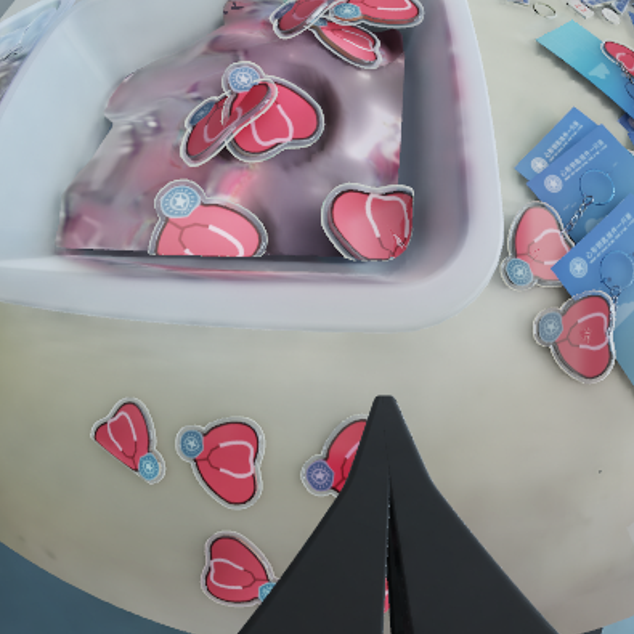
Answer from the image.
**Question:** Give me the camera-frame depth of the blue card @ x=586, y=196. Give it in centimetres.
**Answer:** around 19.4 cm

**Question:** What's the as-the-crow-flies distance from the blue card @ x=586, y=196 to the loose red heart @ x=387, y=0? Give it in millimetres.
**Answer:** around 178 mm

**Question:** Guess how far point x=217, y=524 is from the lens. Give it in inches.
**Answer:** around 8.2 in

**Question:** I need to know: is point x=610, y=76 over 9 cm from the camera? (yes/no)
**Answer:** yes

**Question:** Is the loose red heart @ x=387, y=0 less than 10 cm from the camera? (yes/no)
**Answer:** no

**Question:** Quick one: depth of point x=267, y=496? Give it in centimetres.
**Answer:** around 20.8 cm

